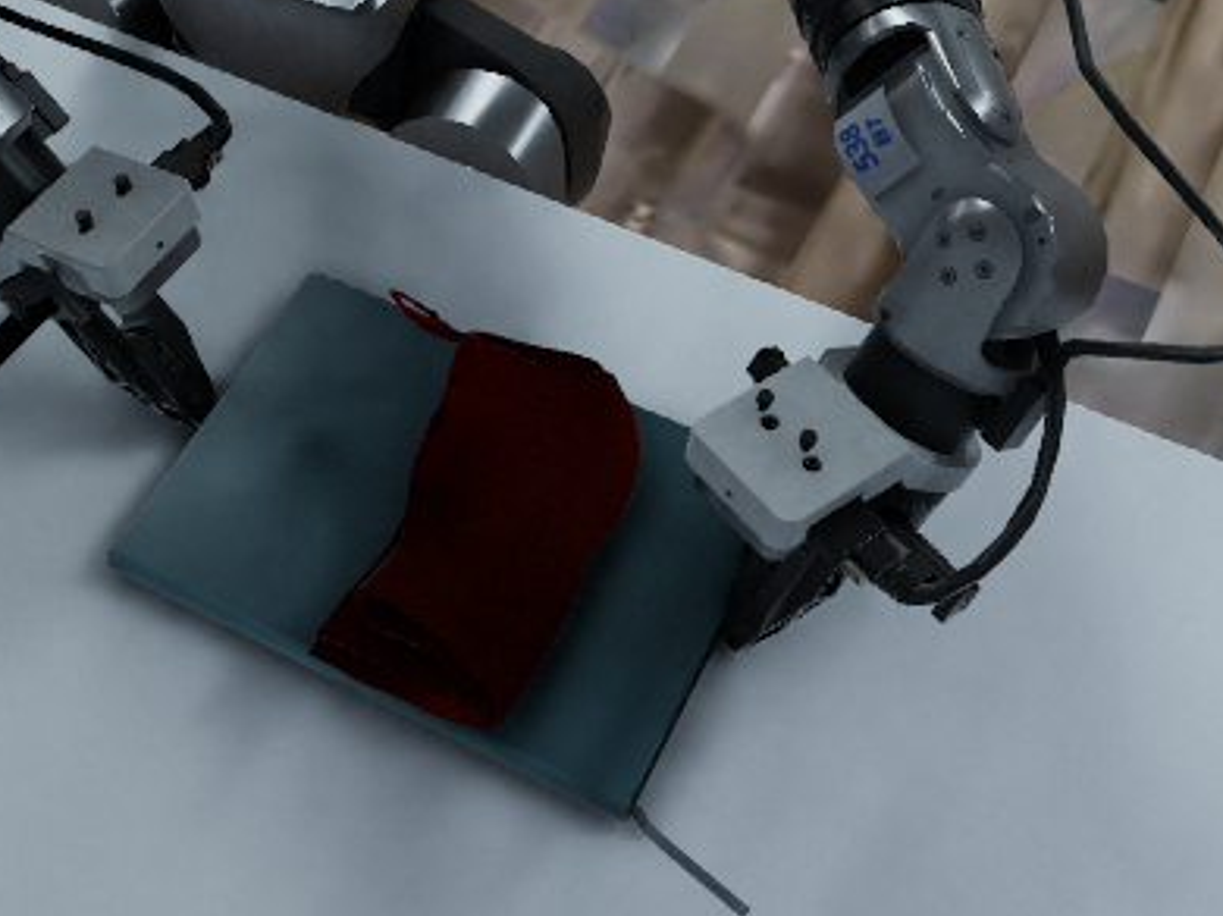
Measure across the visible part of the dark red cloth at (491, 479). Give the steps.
Real span ≈ 14.0 cm
Opposite edges: (438, 717), (522, 342)
Span in the image = √((522 - 438)² + (717 - 342)²) = 384 px
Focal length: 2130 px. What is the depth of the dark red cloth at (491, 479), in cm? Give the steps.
Distance from the camera = focal length × real span / span in the image = 2130 × 14.0 / 384 = 77.7 cm
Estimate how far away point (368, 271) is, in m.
0.90
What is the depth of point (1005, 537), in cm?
66.4
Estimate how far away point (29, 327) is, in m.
0.81
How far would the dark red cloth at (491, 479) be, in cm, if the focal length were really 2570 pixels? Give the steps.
Distance from the camera = focal length × real span / span in the image = 2570 × 14.0 / 384 = 93.7 cm
